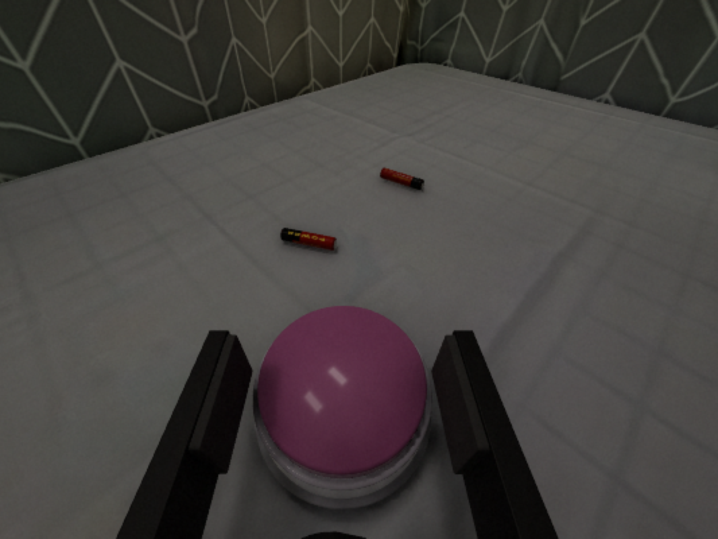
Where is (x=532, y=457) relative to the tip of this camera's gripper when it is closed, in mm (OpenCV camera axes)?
(86, 54, 26)

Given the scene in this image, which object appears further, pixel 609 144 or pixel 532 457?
pixel 609 144

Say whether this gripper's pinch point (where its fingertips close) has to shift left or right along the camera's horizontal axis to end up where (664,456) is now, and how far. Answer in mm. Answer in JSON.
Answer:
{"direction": "right", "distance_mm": 147}

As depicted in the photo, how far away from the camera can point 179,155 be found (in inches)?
12.71

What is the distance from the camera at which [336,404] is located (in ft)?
0.364

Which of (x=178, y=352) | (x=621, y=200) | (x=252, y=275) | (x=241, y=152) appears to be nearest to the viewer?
(x=178, y=352)

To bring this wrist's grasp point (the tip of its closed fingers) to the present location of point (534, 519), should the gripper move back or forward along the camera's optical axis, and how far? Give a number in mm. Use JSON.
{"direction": "back", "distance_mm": 44}

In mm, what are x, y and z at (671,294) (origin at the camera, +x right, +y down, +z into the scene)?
(209, 16, 209)

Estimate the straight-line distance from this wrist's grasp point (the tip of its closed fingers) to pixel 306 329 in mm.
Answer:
28

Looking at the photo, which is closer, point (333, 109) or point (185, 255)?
point (185, 255)

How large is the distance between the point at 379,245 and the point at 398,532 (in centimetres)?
16.8

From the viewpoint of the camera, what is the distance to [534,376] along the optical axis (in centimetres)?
16.6

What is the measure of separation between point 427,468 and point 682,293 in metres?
0.215

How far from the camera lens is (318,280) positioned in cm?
20.6

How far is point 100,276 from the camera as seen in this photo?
20.2 cm

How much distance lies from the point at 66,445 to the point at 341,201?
0.767 ft

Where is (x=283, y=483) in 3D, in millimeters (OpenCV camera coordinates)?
(-32, 89, 123)

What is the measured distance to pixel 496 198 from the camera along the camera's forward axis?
0.281 meters

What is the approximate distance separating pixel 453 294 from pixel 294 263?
0.114 metres

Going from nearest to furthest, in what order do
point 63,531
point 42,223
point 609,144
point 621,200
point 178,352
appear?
point 63,531 < point 178,352 < point 42,223 < point 621,200 < point 609,144

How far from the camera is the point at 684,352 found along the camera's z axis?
179 millimetres

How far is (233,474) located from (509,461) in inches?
4.55

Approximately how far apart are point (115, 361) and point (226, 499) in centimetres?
10.1

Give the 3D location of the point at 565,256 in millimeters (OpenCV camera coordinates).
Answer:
(154, -10, 230)

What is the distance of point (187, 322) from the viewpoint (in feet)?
0.590

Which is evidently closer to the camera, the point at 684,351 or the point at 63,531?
the point at 63,531

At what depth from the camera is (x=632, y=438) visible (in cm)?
14.7
